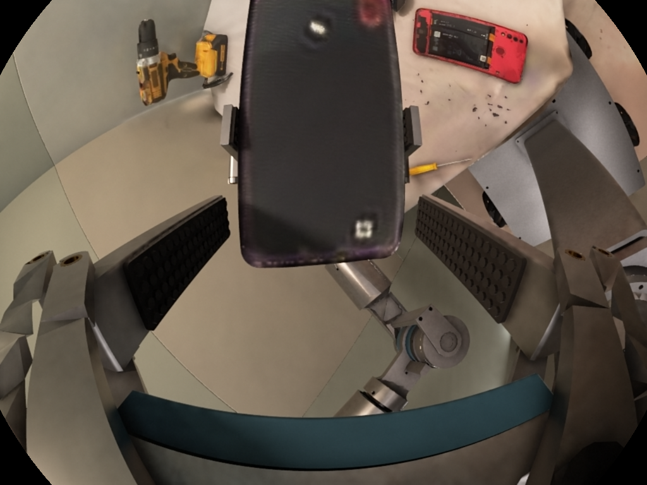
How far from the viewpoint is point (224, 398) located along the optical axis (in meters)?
0.399

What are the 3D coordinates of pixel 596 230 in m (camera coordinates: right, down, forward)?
(0.322, -0.015, 0.168)

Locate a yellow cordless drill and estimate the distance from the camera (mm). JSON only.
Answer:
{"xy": [153, 60], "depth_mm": 335}

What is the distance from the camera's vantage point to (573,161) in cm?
27.2

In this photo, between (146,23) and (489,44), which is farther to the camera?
(146,23)

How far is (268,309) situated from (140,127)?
2.022ft

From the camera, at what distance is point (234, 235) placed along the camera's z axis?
54.8cm

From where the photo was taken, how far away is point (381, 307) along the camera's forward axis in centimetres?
39.1

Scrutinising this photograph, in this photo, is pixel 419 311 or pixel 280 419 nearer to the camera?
pixel 280 419

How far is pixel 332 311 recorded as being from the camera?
584 millimetres

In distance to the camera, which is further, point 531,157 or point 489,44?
point 531,157

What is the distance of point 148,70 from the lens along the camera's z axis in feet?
1.129

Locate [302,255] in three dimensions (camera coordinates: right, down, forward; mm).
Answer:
(-11, 7, 126)

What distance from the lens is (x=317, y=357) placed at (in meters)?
0.520

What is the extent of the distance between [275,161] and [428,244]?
0.266 ft

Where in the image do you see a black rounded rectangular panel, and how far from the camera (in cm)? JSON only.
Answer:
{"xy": [296, 57], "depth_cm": 10.4}

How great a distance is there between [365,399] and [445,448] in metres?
0.321

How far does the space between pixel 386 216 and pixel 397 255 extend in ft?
2.183

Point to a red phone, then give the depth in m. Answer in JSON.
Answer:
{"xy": [486, 44], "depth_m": 0.215}

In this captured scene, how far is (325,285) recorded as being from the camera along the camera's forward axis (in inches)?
23.71
